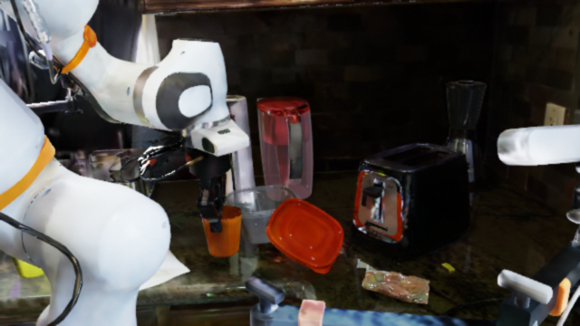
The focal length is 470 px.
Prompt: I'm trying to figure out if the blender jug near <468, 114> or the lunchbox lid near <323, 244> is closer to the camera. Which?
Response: lunchbox lid

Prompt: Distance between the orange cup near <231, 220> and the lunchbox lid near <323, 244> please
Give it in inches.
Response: 7.9

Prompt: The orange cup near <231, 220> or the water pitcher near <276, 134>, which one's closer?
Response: orange cup

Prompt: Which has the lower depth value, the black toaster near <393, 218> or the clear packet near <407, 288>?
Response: clear packet

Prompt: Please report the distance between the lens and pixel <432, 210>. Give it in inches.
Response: 37.1

